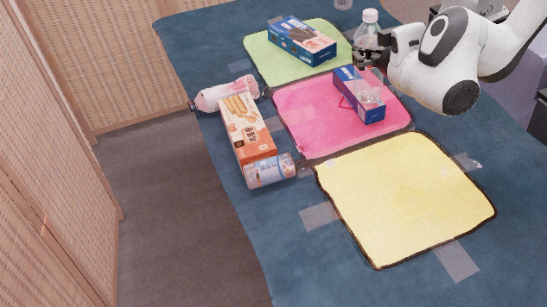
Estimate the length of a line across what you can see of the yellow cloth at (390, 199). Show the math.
Real span: about 36.4 cm
Endpoints: (319, 188), (496, 216)
Apparent span = sqrt((496 - 319)^2 + (216 - 188)^2) = 179 px
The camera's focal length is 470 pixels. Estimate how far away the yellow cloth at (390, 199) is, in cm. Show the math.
Distance from the camera = focal length * real span / apparent span = 470 * 36.4 / 179 = 95.6 cm
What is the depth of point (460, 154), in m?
1.070
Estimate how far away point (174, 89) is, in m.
2.200
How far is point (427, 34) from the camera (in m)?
0.809
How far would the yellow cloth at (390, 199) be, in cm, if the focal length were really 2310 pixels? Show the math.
Distance from the camera = focal length * real span / apparent span = 2310 * 36.4 / 179 = 469.7 cm
